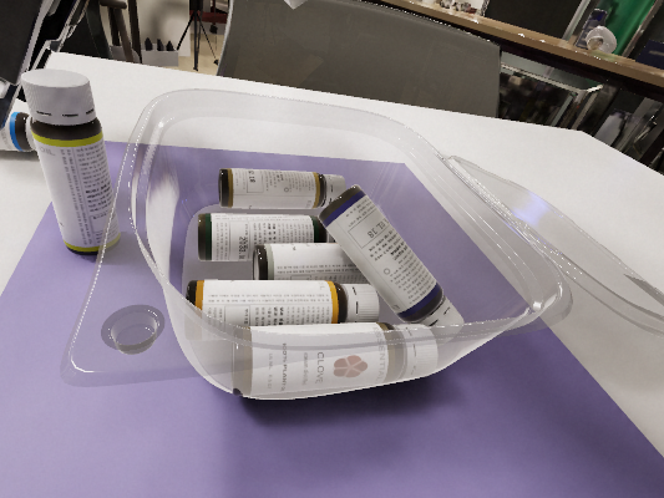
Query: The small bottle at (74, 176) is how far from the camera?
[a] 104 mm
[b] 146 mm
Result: b
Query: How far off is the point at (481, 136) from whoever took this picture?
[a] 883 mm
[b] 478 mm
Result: b
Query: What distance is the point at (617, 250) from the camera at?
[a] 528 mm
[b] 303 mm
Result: b
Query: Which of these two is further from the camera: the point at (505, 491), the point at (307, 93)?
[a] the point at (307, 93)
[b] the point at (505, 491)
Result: a
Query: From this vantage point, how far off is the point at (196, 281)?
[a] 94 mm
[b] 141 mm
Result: b
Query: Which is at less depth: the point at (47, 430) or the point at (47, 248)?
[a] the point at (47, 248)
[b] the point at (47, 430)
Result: b
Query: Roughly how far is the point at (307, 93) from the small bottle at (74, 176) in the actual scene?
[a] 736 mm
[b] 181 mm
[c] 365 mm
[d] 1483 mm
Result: c
